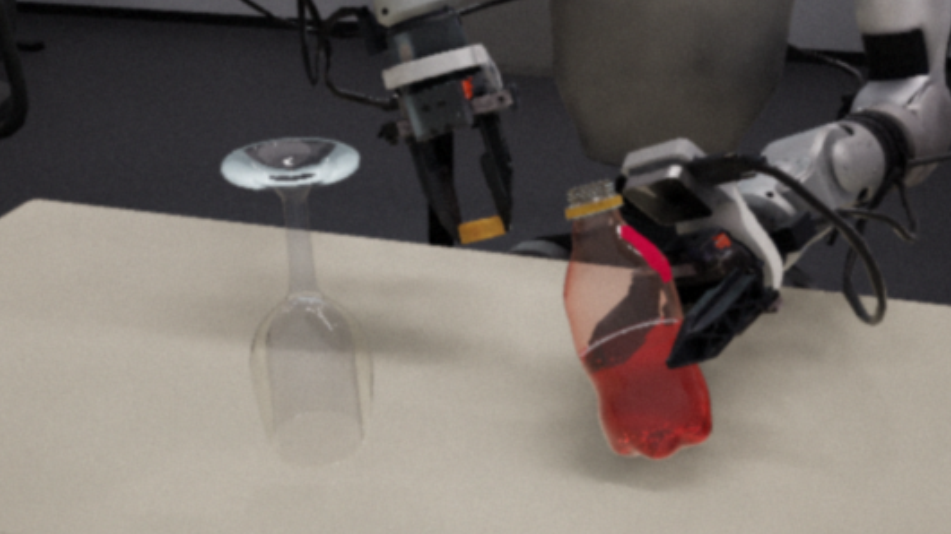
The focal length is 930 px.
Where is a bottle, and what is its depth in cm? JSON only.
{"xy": [621, 332], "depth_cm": 49.5}
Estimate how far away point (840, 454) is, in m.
0.539
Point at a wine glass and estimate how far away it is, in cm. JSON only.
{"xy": [307, 350], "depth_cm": 49.6}
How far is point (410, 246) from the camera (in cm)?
78.6
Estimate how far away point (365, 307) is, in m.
0.697
